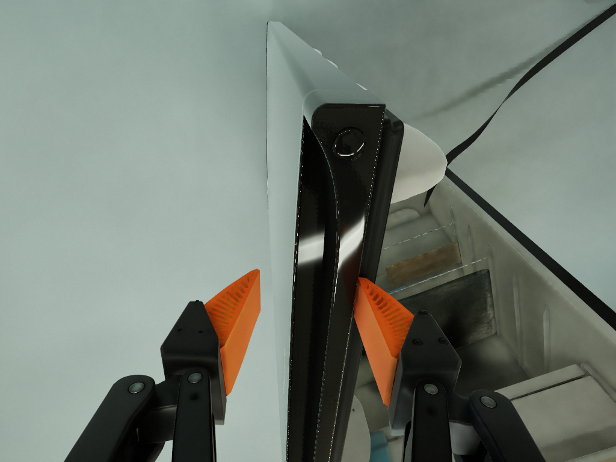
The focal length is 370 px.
Query: How do the brown strip seen at [410, 264] and point [580, 385] compare, which is closer to the camera?
Result: point [580, 385]
Query: From the camera, how far is point [34, 334]? Measure in cm. Digits only.
Result: 123.1
Query: distance camera point [267, 361]
Measure in cm. Digits only.
Result: 144.2
